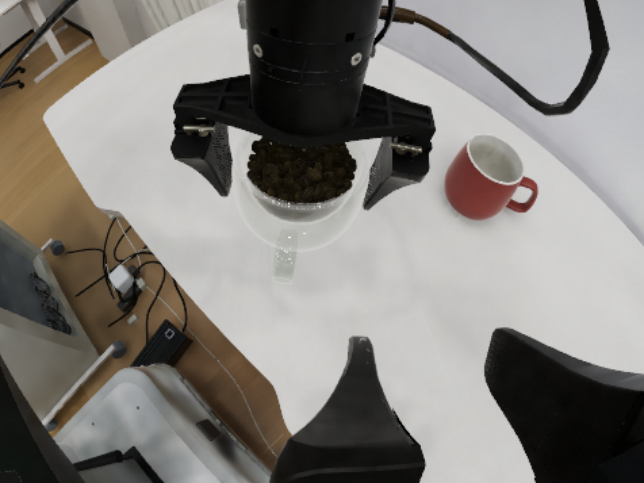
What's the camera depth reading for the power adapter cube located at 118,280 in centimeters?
About 104.8 cm
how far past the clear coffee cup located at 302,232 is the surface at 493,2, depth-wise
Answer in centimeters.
About 18.4 cm
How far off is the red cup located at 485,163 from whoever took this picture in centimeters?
About 43.1 cm
